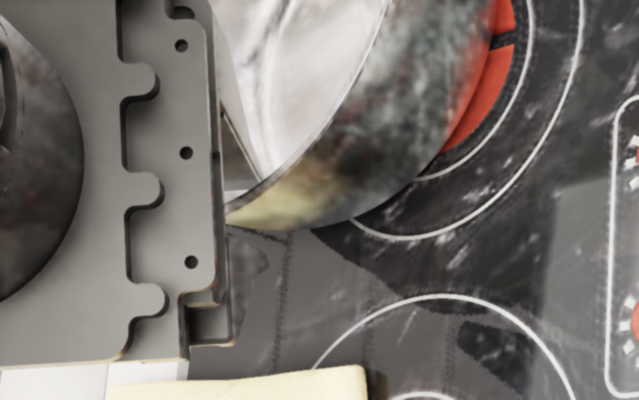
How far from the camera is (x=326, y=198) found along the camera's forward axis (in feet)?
1.383

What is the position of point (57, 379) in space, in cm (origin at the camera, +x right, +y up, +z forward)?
(-7.4, -5.1, 51.0)

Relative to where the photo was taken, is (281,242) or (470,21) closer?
(470,21)

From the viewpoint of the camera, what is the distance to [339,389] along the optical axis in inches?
16.92

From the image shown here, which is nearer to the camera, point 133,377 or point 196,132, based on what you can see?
point 196,132

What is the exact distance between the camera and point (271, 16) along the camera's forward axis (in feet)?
1.639

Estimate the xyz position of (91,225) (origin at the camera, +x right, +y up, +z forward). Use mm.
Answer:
(-41, -5, 323)

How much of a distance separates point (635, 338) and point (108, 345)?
120 millimetres

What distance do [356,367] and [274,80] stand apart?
9.7 centimetres

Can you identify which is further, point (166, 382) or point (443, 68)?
point (166, 382)

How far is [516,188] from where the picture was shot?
0.416m

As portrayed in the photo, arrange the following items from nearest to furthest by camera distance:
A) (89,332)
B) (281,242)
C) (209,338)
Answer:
(89,332) → (209,338) → (281,242)

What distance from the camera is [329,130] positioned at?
0.401 metres

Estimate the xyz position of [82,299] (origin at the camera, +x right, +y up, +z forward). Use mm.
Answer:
(-42, -18, 321)

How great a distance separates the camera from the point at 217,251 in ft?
1.113

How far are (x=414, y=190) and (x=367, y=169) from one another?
2.8 cm

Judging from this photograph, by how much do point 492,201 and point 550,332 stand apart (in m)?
0.039

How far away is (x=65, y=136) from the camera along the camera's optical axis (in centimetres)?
30.9

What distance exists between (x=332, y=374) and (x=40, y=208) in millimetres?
146

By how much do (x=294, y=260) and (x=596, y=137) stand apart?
0.099 meters

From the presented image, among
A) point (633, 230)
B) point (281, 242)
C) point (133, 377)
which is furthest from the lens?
point (133, 377)

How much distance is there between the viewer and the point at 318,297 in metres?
0.457

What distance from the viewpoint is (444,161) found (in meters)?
0.436
